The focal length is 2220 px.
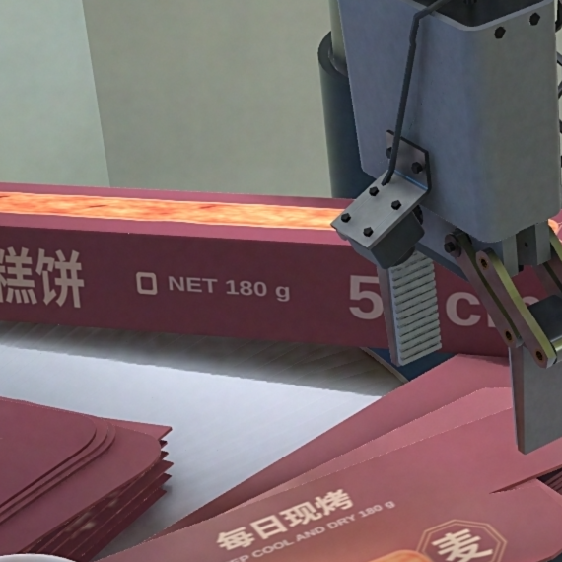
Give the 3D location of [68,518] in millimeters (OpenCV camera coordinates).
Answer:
(-102, 114, 1076)

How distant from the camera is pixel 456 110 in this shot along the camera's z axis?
2.804 feet

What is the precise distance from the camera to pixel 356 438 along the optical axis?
1.133 m

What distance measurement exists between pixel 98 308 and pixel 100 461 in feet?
0.545

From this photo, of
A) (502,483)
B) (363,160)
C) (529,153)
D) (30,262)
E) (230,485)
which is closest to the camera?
(529,153)

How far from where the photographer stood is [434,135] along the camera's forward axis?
2.877 feet

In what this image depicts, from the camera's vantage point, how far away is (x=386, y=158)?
36.14 inches

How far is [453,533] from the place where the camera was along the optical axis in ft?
3.409

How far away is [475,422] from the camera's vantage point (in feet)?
3.664

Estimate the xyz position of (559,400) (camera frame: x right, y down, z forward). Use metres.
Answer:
(0.116, 0.050, 0.925)

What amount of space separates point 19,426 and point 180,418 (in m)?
0.095

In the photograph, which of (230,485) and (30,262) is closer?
(230,485)

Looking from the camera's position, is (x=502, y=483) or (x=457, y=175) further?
(x=502, y=483)

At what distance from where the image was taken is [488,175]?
86.0 centimetres

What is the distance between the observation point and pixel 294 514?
3.494 ft

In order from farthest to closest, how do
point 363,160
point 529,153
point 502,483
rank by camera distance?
point 502,483 > point 363,160 > point 529,153

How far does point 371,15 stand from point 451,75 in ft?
0.174

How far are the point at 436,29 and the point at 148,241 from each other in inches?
16.83

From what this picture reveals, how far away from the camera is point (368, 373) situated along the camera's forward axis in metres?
1.236

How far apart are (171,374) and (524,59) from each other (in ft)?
1.505

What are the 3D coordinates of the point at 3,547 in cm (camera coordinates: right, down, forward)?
(-13.2, 12.7, 106.4)

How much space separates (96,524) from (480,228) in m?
0.326

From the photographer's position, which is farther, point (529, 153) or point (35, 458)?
point (35, 458)
